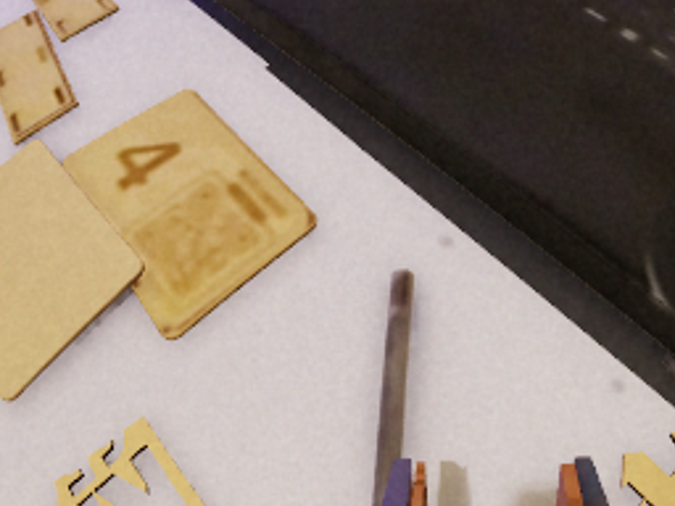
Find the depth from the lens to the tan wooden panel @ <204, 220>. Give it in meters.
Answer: Close to 0.245 meters.
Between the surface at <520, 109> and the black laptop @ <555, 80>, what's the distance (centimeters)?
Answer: About 2.4 centimeters, straight-line.
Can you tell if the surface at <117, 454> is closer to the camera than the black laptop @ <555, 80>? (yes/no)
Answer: yes
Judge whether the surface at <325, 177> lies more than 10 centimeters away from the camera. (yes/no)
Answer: yes
